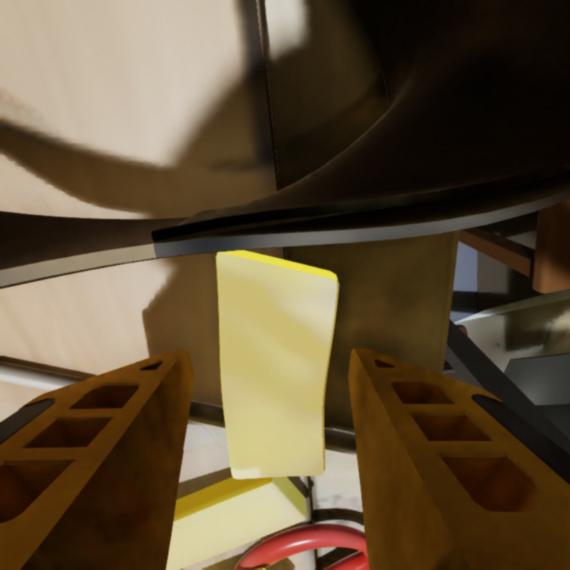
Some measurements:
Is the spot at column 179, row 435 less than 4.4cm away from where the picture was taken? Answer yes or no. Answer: no
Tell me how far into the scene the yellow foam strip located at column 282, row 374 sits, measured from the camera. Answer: about 8.5cm
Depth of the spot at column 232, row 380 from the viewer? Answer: about 8.6cm
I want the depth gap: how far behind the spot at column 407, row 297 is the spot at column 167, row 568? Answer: about 2.9cm
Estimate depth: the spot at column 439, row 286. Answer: about 9.1cm
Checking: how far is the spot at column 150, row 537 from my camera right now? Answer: about 6.2cm
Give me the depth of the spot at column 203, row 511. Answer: about 10.9cm
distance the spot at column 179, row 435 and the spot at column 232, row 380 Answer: about 2.1cm
